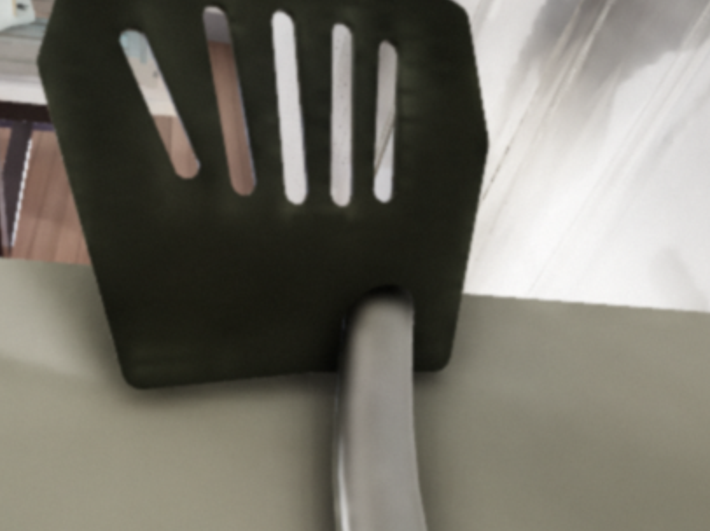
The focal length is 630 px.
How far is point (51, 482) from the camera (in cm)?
9.9
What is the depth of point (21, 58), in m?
0.77
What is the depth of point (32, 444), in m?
0.10
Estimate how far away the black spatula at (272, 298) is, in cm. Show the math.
Actual span ~ 7.2 cm
Opposite edges: (100, 298), (461, 298)
Span in the image = 461 - 100 = 361 px
Distance from the camera = focal length * actual span / span in the image = 630 * 7.2 / 361 = 12.6 cm
